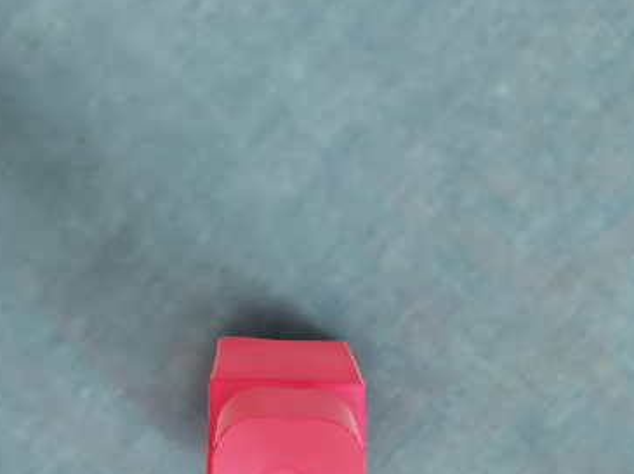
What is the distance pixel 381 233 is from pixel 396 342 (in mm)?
27

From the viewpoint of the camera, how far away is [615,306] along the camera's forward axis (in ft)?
0.754

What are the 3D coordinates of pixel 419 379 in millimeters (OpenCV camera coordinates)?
(25, 35, 230)

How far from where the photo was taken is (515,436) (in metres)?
0.233

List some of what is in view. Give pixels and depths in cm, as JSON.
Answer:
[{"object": "red block", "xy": [278, 464], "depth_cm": 17.2}]

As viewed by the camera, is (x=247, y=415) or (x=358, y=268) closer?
(x=247, y=415)

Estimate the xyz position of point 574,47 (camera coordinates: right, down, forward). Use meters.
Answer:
(0.060, -0.044, 0.222)

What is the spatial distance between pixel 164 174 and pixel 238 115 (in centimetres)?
2.3

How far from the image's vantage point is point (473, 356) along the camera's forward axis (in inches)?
9.04

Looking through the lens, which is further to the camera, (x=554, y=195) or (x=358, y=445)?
(x=554, y=195)

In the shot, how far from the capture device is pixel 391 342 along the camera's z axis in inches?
8.99

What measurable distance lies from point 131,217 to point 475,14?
94 mm

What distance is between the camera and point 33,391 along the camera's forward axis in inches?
8.88

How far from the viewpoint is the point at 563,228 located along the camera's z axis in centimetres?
22.7

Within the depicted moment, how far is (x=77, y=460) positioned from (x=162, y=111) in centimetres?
8.9

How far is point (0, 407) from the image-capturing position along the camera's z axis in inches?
8.89

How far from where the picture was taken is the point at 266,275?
22.5 centimetres

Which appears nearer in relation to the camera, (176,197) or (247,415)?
(247,415)
